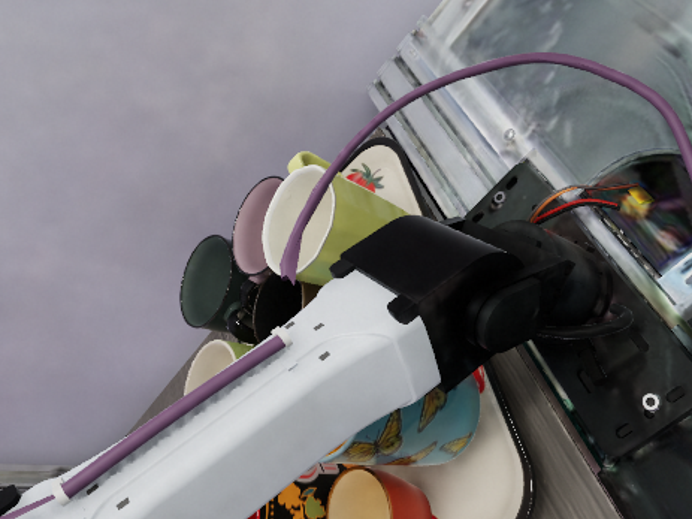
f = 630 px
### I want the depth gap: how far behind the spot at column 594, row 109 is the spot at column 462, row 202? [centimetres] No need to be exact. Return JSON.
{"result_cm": 9}

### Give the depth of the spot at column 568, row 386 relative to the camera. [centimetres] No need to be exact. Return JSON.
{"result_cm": 38}

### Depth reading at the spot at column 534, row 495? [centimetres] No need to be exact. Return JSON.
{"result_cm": 38}

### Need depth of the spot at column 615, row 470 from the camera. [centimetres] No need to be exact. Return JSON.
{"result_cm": 36}

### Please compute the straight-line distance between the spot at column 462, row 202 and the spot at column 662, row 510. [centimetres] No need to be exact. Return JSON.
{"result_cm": 26}

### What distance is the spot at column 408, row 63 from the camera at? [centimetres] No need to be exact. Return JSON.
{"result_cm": 59}

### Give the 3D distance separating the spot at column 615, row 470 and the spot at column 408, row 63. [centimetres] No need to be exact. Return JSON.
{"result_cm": 39}

